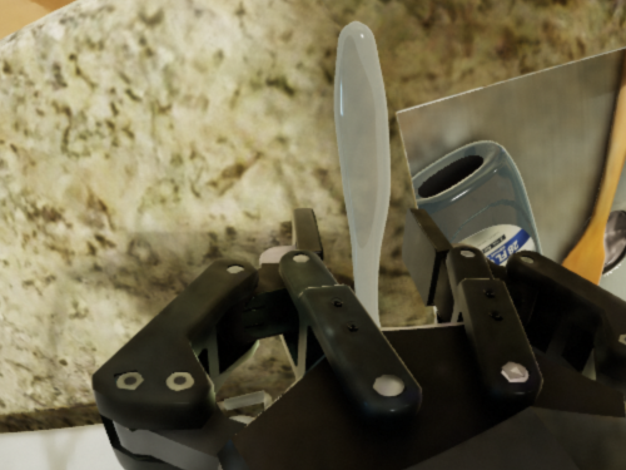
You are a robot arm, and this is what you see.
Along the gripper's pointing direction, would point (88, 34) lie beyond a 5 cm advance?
no
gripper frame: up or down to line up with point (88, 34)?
up
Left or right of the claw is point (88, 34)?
left
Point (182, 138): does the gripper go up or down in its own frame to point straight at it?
up
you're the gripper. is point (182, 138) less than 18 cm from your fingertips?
yes
